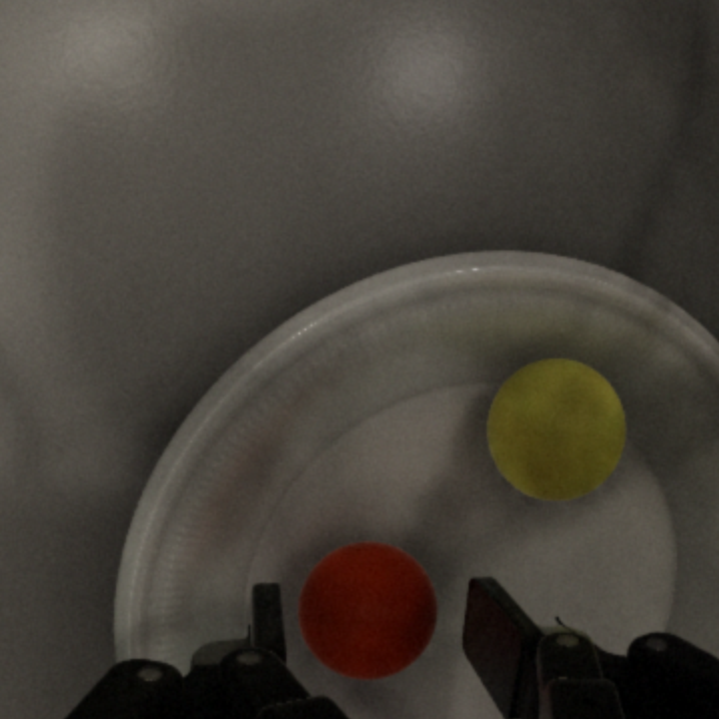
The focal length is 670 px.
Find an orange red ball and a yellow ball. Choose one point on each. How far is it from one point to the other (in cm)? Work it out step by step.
Orange red ball: at (361, 615), depth ≈ 16.3 cm
Yellow ball: at (557, 415), depth ≈ 15.7 cm
Offset across the image ≈ 7.1 cm
Depth offset = 16.3 - 15.7 = 0.6 cm
Distance = √(offset across the image² + depth offset²) = √(7.1² + 0.6²) = 7.1 cm
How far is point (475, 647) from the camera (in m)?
0.156
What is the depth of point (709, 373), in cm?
16.9
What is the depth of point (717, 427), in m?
0.175
